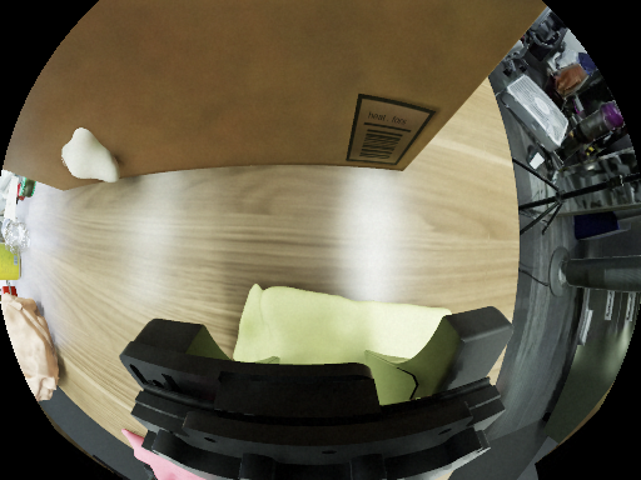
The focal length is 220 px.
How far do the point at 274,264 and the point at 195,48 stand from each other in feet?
0.465

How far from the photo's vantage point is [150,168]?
0.512 feet

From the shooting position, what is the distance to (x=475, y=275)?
15.9 centimetres

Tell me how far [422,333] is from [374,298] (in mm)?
45

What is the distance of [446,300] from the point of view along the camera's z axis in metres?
0.158

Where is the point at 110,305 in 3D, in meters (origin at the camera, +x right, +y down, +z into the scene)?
(-0.227, 0.071, 0.161)

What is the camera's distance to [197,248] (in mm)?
164

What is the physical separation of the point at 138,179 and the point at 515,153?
152.9cm

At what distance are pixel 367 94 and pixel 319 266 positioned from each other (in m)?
0.117

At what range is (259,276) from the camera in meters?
0.161

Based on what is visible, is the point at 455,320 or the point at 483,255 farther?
the point at 483,255

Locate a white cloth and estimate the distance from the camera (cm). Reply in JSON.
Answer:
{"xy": [79, 163], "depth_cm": 9.3}

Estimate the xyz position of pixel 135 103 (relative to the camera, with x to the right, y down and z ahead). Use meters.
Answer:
(-0.097, -0.072, 0.073)

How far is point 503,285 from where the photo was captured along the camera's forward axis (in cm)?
15.7

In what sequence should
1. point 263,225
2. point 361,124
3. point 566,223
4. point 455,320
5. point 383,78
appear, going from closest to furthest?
point 455,320 < point 383,78 < point 361,124 < point 263,225 < point 566,223

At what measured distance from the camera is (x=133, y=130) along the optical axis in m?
0.097

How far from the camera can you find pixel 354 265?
0.161 meters

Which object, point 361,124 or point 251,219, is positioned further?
point 251,219
